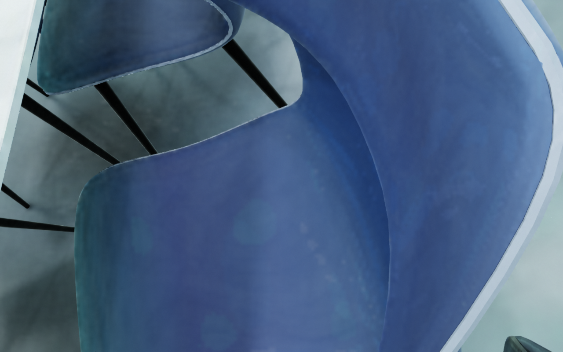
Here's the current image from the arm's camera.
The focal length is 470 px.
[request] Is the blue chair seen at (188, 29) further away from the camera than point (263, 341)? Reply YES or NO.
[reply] YES
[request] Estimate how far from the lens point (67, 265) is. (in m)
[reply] 1.213 meters
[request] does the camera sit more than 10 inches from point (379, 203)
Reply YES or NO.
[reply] YES
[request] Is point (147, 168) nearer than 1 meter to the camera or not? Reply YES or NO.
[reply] YES
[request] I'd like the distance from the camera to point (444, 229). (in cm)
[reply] 23.4 centimeters
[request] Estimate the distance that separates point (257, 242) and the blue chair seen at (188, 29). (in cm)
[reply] 39.2 centimeters
